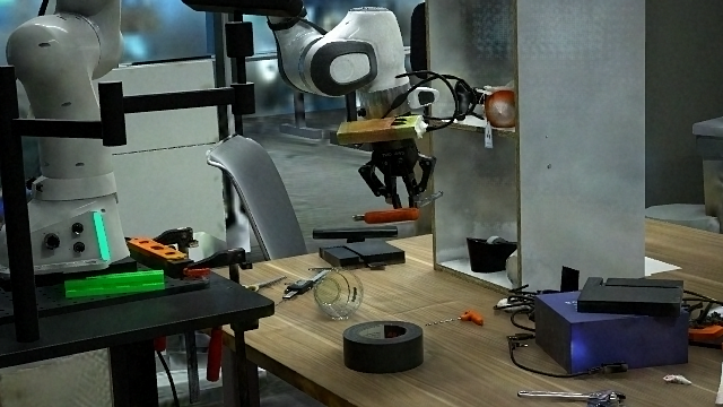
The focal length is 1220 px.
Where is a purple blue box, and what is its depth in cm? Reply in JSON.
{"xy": [639, 339], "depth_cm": 184.1}
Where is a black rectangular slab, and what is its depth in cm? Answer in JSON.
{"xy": [598, 301], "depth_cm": 185.5}
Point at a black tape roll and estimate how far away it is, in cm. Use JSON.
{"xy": [367, 345], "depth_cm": 187.1}
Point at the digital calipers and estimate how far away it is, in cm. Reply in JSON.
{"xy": [298, 289], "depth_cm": 236.3}
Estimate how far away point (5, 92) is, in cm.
160.7
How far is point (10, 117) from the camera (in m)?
1.615
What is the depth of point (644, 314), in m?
1.839
